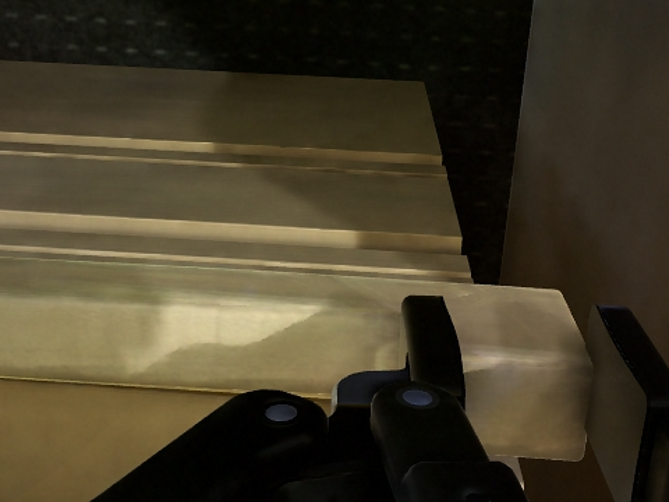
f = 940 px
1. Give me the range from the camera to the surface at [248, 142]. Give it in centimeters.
About 53.9 cm.
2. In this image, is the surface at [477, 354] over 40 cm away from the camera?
No
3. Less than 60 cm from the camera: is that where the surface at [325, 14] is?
No
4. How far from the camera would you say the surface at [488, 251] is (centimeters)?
About 90.0 cm from the camera.
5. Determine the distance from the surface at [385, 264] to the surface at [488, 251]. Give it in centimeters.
They're about 55.2 cm apart.
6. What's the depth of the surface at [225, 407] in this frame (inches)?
4.7 in.
